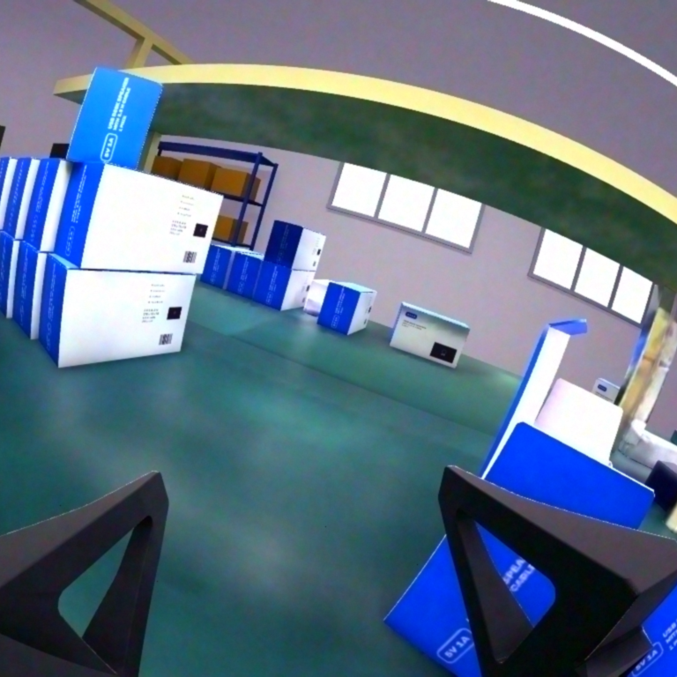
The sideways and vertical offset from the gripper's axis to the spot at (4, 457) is 8.4 inches to the left and 2.4 inches down.
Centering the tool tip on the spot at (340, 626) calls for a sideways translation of 0.8 inches to the right.
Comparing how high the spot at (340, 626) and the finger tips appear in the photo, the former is lower.
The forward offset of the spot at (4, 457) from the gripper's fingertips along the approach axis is 2.9 inches.
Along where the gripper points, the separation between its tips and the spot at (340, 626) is 0.7 inches.
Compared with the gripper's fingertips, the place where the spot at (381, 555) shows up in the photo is lower.
